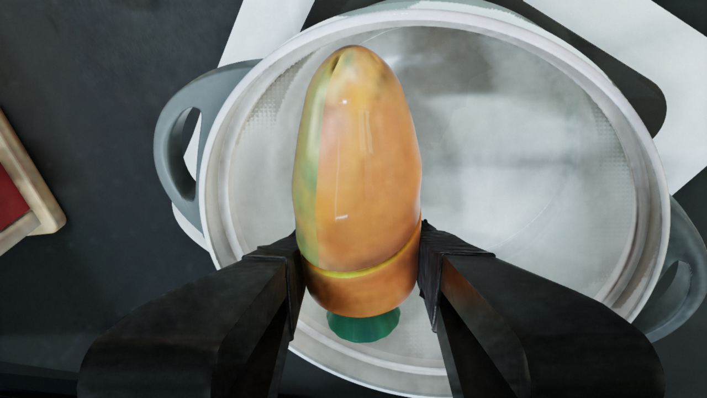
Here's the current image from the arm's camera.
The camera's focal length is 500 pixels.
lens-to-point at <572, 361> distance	7cm
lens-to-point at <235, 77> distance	12cm
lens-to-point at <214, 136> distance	12cm
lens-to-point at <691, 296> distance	13cm
